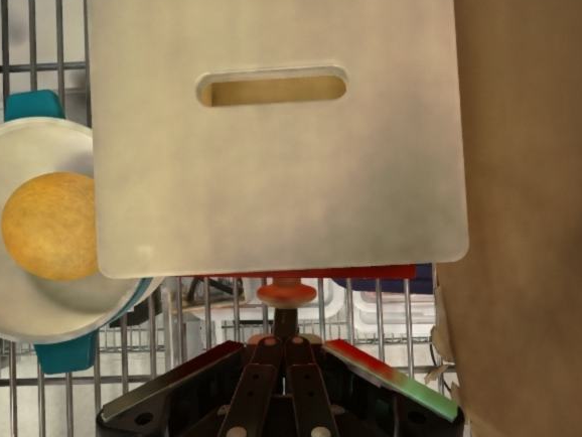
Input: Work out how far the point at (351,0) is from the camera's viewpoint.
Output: 14.9 cm.
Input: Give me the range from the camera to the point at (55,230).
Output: 19.6 cm.
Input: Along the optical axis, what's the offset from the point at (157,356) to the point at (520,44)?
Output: -81.7 cm.
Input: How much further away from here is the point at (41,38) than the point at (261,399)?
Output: 88.2 cm.
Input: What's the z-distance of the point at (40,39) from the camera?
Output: 100.4 cm.
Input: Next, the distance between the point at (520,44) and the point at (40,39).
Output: 120.7 cm.
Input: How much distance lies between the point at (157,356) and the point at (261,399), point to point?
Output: 98.4 cm.
